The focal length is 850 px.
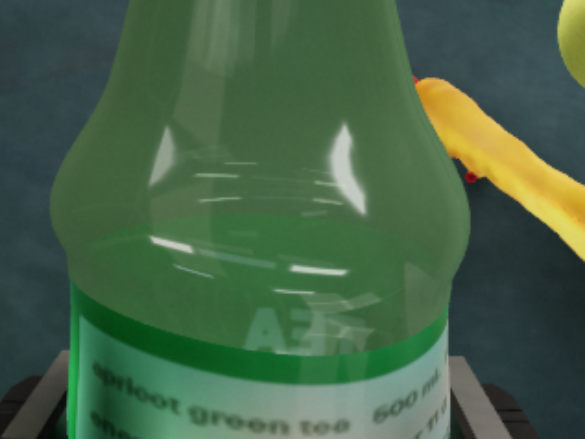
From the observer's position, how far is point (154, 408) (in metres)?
0.105

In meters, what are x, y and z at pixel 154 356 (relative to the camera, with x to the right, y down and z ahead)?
(-0.017, 0.017, 0.104)

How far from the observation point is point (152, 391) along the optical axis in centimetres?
10.5

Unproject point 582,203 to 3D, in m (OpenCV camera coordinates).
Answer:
(0.140, -0.007, 0.421)

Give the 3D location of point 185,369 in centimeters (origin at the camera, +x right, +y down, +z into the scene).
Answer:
(-1.3, 1.8, 10.2)

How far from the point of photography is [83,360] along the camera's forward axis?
0.376 ft

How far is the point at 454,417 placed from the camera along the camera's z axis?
126 millimetres

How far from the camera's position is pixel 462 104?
0.439 m

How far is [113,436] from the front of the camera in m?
0.110

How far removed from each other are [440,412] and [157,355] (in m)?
0.043

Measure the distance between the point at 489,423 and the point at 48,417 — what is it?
0.065 m

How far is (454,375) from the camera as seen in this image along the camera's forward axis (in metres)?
0.142

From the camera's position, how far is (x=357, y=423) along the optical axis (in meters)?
0.106

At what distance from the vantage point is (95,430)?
0.370 ft
